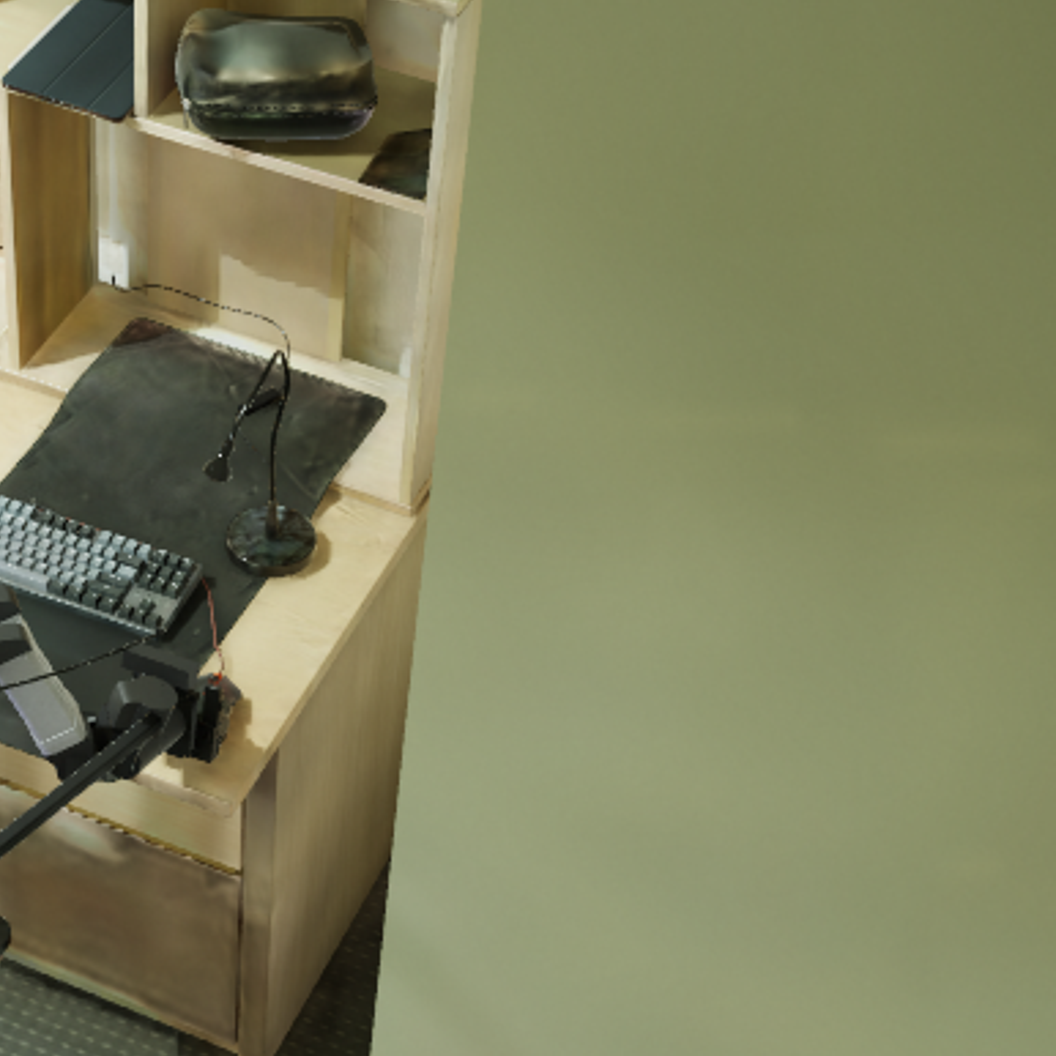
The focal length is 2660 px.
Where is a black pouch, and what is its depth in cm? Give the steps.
Pixel: (277, 56)
Opposite edges: (175, 73), (374, 73)
Size in the image = 374 - 175 = 199 px
Real size ≈ 24.2 cm
Distance = focal length · real size / size in the image = 2660 · 24.2 / 199 = 323.5 cm
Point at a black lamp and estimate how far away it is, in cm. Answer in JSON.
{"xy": [274, 537], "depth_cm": 348.1}
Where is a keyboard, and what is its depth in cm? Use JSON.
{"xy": [72, 548], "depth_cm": 345.2}
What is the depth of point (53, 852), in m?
3.741
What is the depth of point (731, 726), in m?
2.225
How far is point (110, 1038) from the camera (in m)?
3.917
